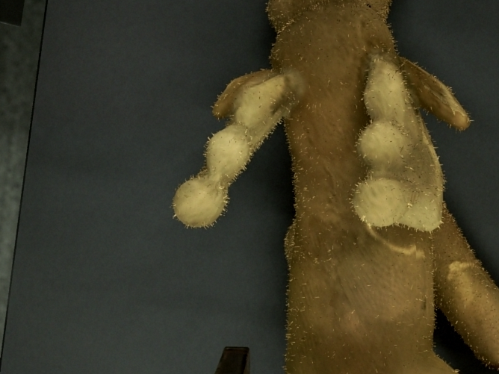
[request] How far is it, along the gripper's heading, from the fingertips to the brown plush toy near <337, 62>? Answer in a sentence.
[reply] The along-axis distance from the fingertips to the brown plush toy near <337, 62> works out to 3.6 cm.
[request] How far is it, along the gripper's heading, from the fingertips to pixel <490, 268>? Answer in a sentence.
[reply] The along-axis distance from the fingertips to pixel <490, 268> works out to 9.3 cm.
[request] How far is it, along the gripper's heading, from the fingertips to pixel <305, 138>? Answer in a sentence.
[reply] The along-axis distance from the fingertips to pixel <305, 138> works out to 4.5 cm.
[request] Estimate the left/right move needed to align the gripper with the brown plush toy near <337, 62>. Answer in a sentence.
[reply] The lateral shift required before the jaws line up with the brown plush toy near <337, 62> is 1.7 cm to the left.
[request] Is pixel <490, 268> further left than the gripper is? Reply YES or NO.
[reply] NO
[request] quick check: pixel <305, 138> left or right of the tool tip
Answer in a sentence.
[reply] Relative to my fingers, pixel <305, 138> is on my left.
